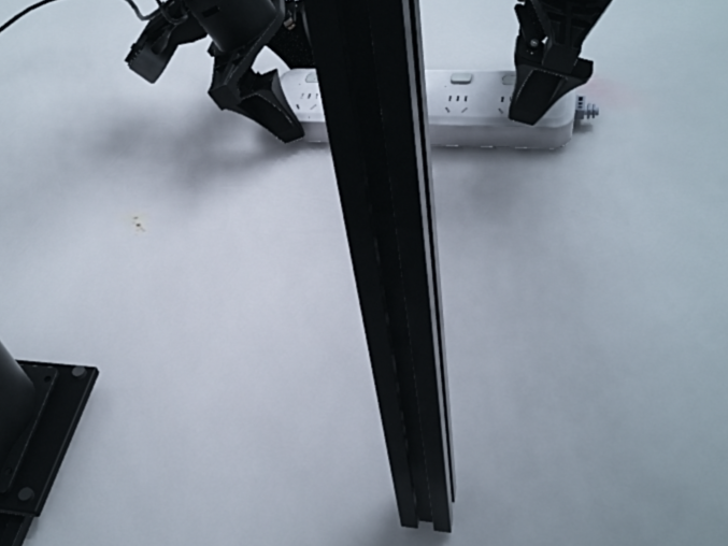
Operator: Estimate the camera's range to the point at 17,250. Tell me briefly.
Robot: Close to 73.1 centimetres.
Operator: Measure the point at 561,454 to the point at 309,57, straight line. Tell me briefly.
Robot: ~41.7 centimetres
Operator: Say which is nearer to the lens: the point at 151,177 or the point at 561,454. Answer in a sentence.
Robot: The point at 561,454 is closest.
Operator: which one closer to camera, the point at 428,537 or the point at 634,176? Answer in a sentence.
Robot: The point at 428,537 is nearer.
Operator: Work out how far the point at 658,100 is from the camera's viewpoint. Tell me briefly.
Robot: Close to 75.7 centimetres.
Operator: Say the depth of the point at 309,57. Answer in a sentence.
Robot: Its depth is about 79.3 centimetres.
